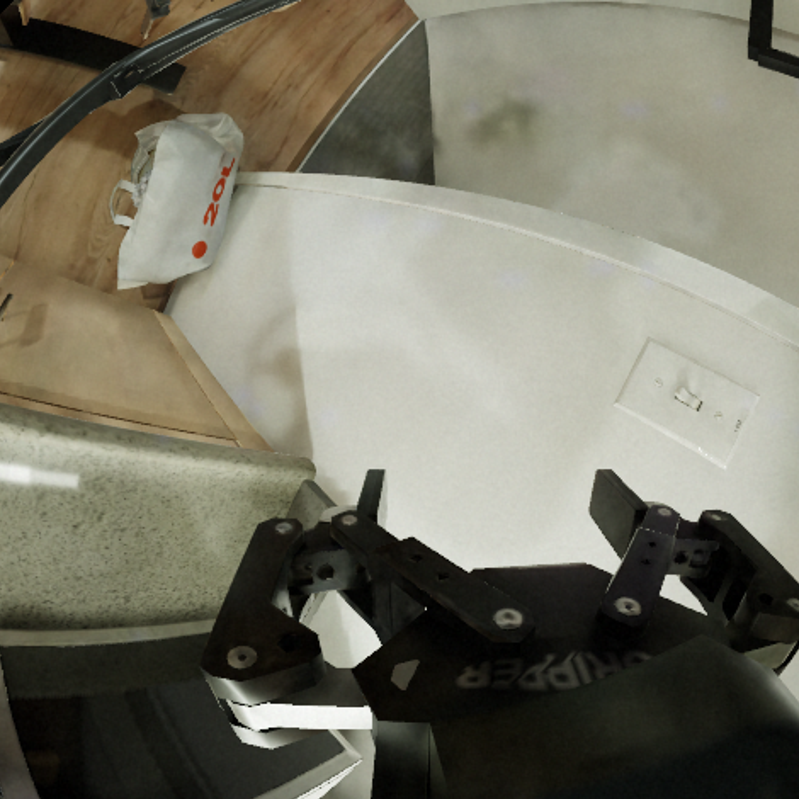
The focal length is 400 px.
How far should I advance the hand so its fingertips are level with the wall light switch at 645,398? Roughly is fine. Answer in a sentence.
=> Ignoring sideways offset, the wall light switch at 645,398 is ahead of the fingertips along the approach axis by 0.14 meters.
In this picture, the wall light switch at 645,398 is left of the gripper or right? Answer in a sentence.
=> Relative to my fingers, the wall light switch at 645,398 is on my right.
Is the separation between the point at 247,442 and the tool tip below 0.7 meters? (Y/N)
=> Y
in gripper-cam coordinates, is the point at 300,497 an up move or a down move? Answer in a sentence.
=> Judging by the wrist camera, the tool tip reaches alignment with the point at 300,497 by moving down.
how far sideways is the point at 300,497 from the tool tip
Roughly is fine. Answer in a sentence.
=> The sideways correction needed to align the end effector with the point at 300,497 is 0.18 meters left.
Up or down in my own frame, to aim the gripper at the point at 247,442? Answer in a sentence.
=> For pointing at the point at 247,442, the required vertical shift in the gripper's own frame is down.
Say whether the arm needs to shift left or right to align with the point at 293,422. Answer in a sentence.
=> To grasp the point at 293,422, the jaws have to slide left.
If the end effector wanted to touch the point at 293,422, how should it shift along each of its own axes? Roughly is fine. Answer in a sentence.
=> In the gripper's own frame, the offset from the fingertips to the point at 293,422 is 0.21 meters left, 0.08 meters down and 0.36 meters forward.
